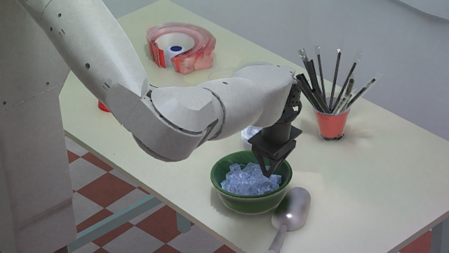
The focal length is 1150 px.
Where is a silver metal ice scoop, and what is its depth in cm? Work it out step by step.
Pixel: (293, 212)
Edge pixels: (272, 215), (303, 226)
Apparent span = √((303 - 272)² + (226 - 215)²) = 33 px
True span ≈ 7.0 cm
Distance = focal length × true span / apparent span = 1150 × 7.0 / 33 = 243.9 cm
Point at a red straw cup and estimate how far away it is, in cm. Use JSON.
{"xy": [330, 128], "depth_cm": 262.1}
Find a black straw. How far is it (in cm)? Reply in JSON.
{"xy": [311, 71], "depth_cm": 263.4}
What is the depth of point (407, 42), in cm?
379.1
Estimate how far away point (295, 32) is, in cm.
415.7
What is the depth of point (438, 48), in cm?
369.2
